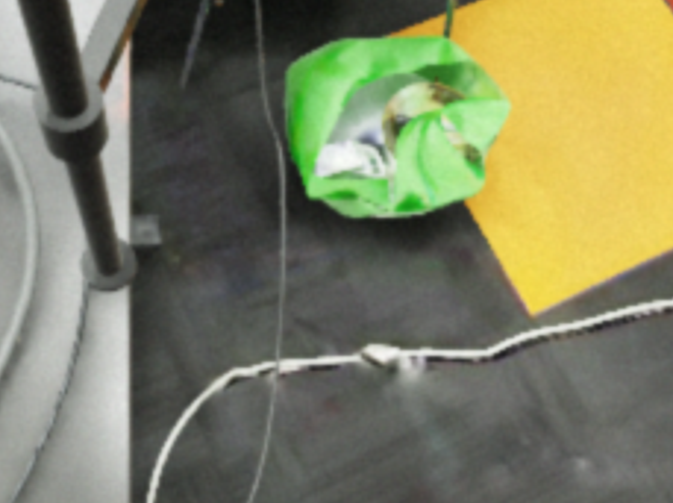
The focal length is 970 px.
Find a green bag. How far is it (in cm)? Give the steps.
Pixel: (421, 136)
Opposite edges: (285, 126), (501, 126)
Size in the image = 501 - 285 = 216 px
Physical size ~ 35.4 cm
Distance = focal length * physical size / size in the image = 970 * 35.4 / 216 = 159.0 cm
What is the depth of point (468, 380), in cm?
166.3
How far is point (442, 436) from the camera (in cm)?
162.3
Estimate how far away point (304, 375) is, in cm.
165.6
